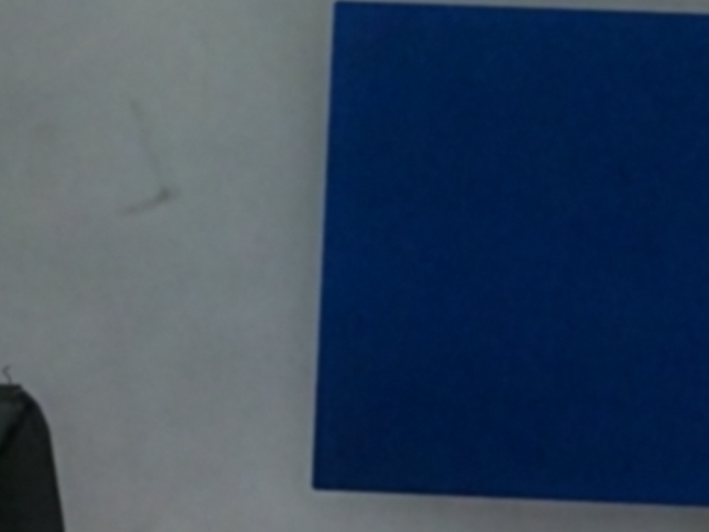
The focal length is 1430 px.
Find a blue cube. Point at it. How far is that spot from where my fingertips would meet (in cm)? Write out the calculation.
Where the fingertips would meet: pixel (563, 489), depth ≈ 12.7 cm
Blue cube: pixel (549, 196), depth ≈ 14.5 cm
Forward = object depth − fingertip depth = 14.5 − 12.7 = 1.8 cm
Right of the fingertips ≈ 0.0 cm
Down from the fingertips ≈ -2.5 cm
Straight-line distance = √(forward² + right² + down²) = √(1.8² + 0.0² + (-2.5)²) = 3.1 cm
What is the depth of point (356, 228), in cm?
14.5
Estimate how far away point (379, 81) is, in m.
0.15
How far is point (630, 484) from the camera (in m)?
0.14
